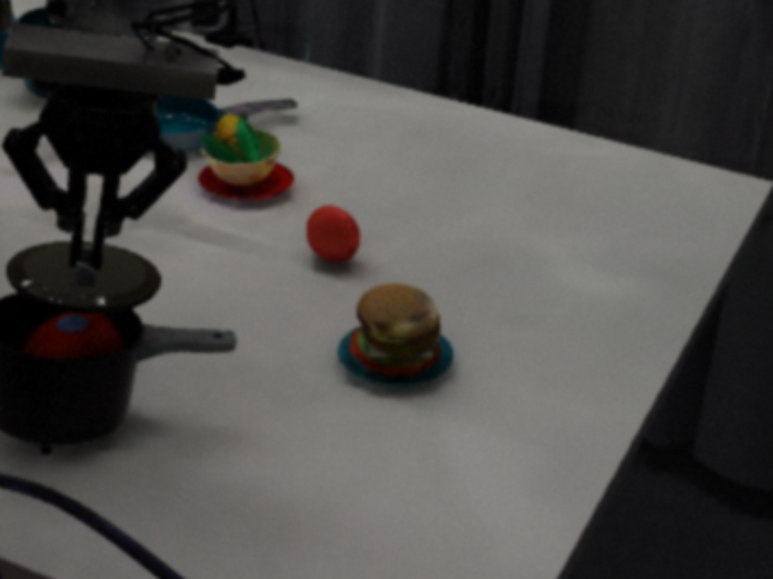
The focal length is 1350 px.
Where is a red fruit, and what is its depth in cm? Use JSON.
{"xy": [340, 229], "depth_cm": 127.5}
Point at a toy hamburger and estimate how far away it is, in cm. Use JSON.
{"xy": [406, 321], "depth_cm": 111.4}
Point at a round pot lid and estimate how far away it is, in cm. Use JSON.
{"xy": [118, 279], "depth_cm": 100.5}
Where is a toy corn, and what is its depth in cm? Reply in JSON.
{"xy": [236, 146], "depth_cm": 140.4}
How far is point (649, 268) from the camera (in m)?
1.36
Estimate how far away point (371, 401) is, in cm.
111.4
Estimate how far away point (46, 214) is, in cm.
133.1
